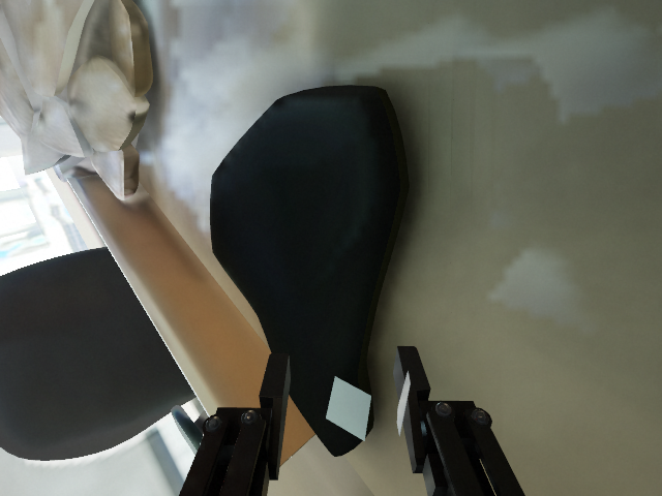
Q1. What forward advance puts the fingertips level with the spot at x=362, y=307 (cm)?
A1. Something like 4.3 cm.

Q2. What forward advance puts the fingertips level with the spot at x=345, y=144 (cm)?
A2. Something like 4.6 cm.

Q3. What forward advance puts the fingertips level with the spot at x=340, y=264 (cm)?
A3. Something like 4.3 cm.

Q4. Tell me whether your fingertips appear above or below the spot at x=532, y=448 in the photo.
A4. In the photo, the fingertips are above the spot at x=532, y=448.

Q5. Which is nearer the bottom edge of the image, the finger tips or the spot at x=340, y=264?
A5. The finger tips are closer to the bottom edge than the spot at x=340, y=264.

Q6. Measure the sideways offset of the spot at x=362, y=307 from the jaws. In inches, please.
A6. Estimate: 0.5 in right.

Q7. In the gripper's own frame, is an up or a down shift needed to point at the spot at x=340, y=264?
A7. Shift up.

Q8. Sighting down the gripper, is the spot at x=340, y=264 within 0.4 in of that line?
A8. No

